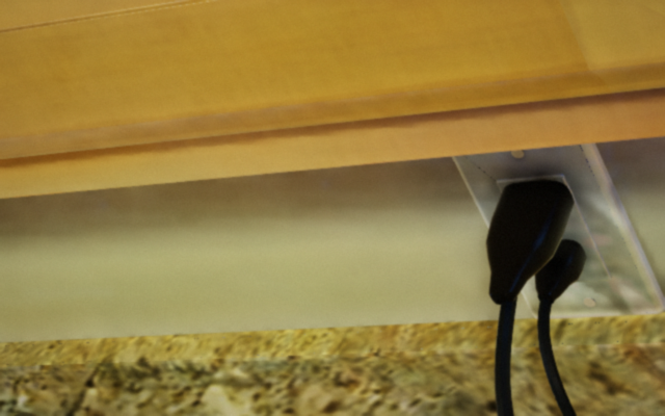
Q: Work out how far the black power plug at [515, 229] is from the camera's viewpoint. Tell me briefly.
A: Roughly 81.8 centimeters.
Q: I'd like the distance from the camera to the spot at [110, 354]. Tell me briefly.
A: Estimated at 103.9 centimeters.
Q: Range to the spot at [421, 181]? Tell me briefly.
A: About 87.5 centimeters.
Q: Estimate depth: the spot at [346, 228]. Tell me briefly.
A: Estimated at 91.7 centimeters.
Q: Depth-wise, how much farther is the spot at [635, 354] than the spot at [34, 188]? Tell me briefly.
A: Around 41.4 centimeters deeper.
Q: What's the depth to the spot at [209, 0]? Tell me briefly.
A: Roughly 36.1 centimeters.
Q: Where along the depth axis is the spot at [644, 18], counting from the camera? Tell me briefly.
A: The depth is 32.7 centimeters.
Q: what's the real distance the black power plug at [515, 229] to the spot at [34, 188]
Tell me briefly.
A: Estimated: 38.5 centimeters.
